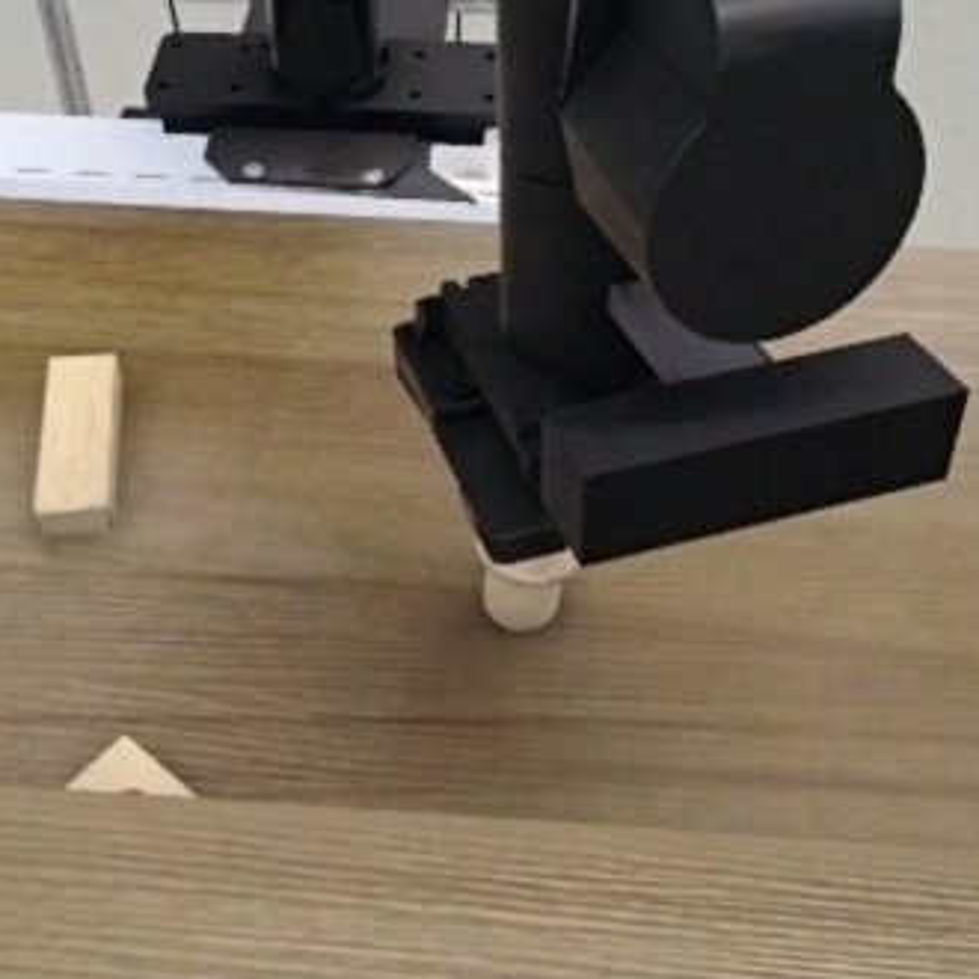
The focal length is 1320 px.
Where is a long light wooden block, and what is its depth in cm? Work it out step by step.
Position in the image: (84, 464)
Opposite edges: (39, 441), (118, 445)
Span in pixels = sqrt((118 - 39)**2 + (445 - 441)**2) = 79 px
Physical span ~ 3.4 cm
Depth = focal length * physical span / span in pixels = 1320 * 3.4 / 79 = 56.8 cm
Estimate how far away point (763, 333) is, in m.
0.269
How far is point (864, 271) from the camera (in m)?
0.265
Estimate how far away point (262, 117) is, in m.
0.730
